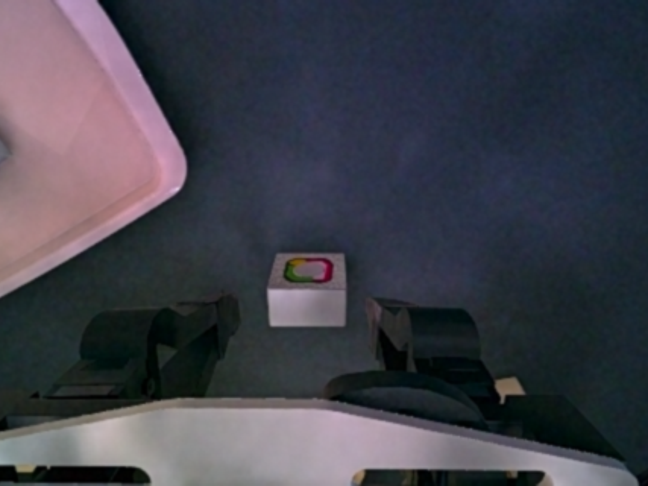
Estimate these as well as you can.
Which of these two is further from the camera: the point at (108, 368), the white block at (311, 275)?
the white block at (311, 275)
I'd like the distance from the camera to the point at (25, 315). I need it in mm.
about 241 millimetres
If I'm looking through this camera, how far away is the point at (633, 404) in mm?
about 265 millimetres
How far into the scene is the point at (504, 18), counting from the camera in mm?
about 172 millimetres
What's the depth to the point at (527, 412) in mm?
about 94 millimetres
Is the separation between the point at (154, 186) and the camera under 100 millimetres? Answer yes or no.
no
